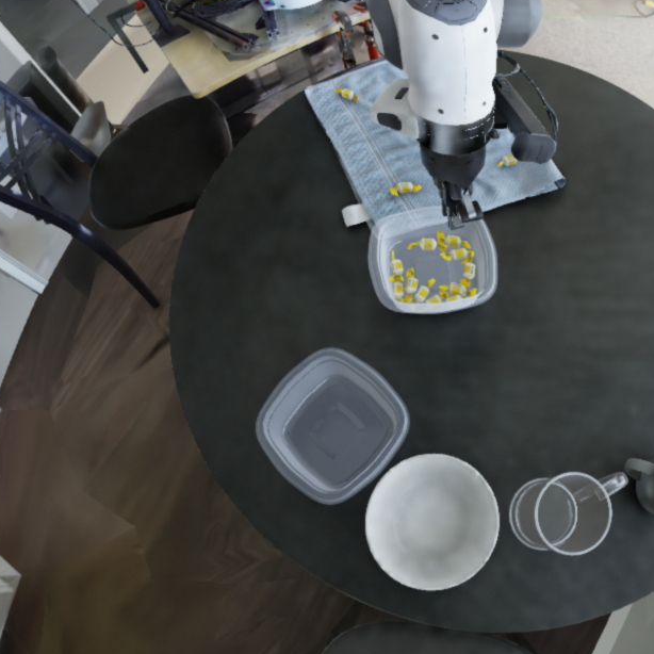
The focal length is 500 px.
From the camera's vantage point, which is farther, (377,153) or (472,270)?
(377,153)

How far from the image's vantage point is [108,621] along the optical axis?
1.340 metres

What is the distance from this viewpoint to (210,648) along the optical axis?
1252mm

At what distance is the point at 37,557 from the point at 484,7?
6.476 ft

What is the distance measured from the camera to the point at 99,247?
135.9 cm

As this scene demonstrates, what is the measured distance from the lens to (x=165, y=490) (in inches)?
57.92

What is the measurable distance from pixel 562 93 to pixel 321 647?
4.901 feet

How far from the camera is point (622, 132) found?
2.554 feet

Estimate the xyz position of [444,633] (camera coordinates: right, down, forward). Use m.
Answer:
(0.225, 0.562, 0.784)

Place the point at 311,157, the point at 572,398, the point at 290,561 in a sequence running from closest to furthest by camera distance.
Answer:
the point at 572,398, the point at 311,157, the point at 290,561

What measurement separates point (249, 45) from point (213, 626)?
156.2 cm

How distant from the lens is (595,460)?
0.591 meters

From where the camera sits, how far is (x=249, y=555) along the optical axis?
1.342 metres

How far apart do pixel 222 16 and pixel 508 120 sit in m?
0.937

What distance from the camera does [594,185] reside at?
74.6 cm

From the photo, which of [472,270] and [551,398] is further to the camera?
[472,270]

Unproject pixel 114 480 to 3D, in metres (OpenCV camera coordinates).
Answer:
(-0.725, 0.500, 1.521)
